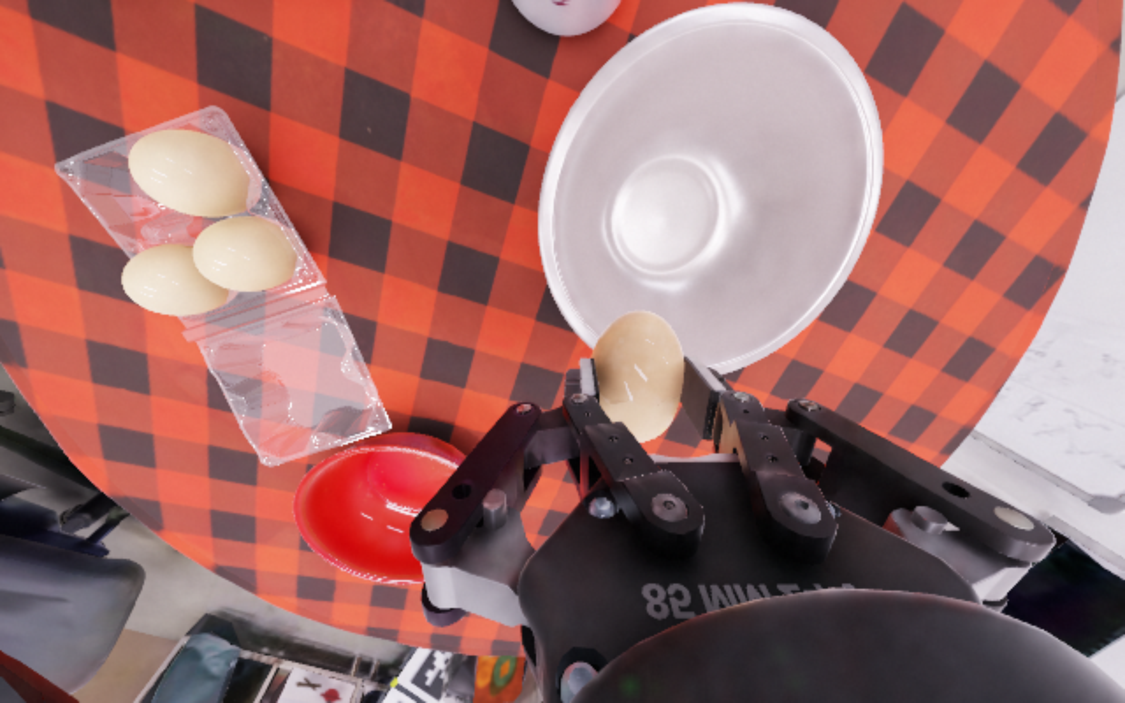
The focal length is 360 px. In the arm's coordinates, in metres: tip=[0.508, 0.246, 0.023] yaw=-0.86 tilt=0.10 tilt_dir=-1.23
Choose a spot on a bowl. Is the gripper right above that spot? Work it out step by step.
Bowl: pixel (753, 152)
Going straight down, the gripper lands at: (624, 358)
Gap right in the picture ≈ 0.107 m
Gap up in the picture ≈ 0.104 m
Picture right, in the arm's axes = (cos(yaw), sin(yaw)) = (cos(-0.86), sin(-0.86)) = (0.652, -0.758)
Picture up, in the arm's axes = (-sin(yaw), cos(yaw)) = (0.758, 0.652)
Move = gap right * picture right + gap up * picture up = 0.107 * (0.652, -0.758) + 0.104 * (0.758, 0.652) = (0.149, -0.013) m
Target = tip + move = (0.508, 0.246) + (0.149, -0.013) = (0.657, 0.233) m
Length of the move = sqrt(0.149^2 + (-0.013)^2) = 0.150 m
Lined up (within 0.02 m)? 0.150 >= 0.02, so no
